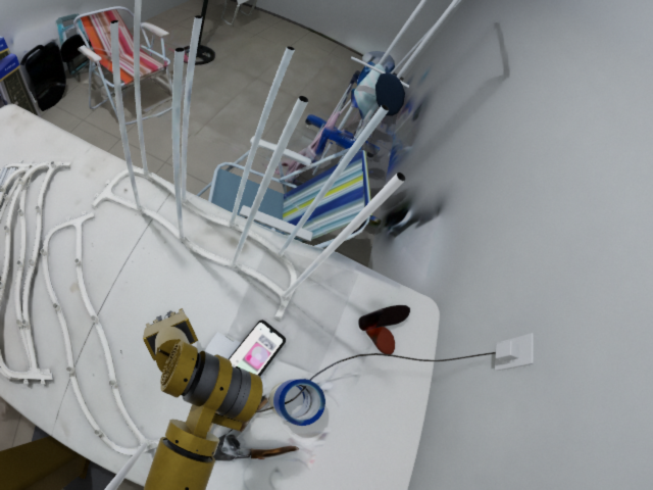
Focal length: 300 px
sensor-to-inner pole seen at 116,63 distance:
303 mm
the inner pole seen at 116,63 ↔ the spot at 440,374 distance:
1096 mm
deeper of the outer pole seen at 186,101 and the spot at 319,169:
the spot at 319,169
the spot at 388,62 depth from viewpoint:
1689 mm
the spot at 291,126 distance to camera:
328 mm
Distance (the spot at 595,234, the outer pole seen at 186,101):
928 mm
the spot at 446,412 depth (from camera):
724 mm
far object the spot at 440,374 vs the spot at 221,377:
the spot at 440,374
